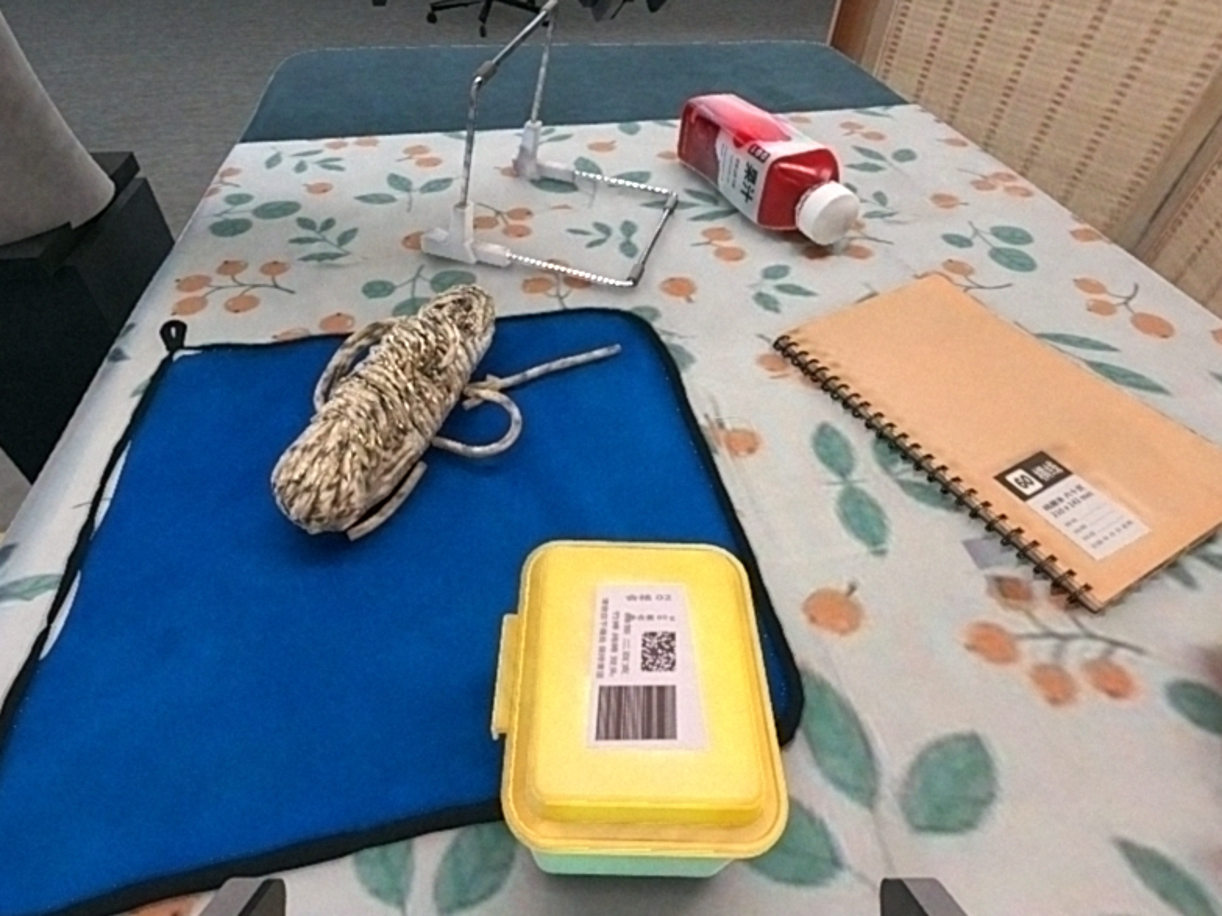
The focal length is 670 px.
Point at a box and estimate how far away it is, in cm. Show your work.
Position in the image: (589, 682)
Endpoints: (494, 709), (770, 709)
Apparent span = 770 − 494 = 276 px
Actual span ≈ 7.9 cm
Distance = focal length × actual span ÷ apparent span = 670 × 7.9 ÷ 276 = 19.2 cm
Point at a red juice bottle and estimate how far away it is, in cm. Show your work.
Position in the image: (731, 136)
Endpoints: (729, 199), (777, 118)
Apparent span = √((777 − 729)² + (199 − 118)²) = 94 px
Actual span ≈ 7.2 cm
Distance = focal length × actual span ÷ apparent span = 670 × 7.2 ÷ 94 = 51.3 cm
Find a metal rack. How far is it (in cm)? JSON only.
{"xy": [431, 241], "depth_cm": 48.2}
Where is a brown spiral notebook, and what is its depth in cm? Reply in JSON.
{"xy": [1033, 406], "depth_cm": 37.5}
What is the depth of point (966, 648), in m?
0.278
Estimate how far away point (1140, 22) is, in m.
0.782
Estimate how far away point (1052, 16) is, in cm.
85.0
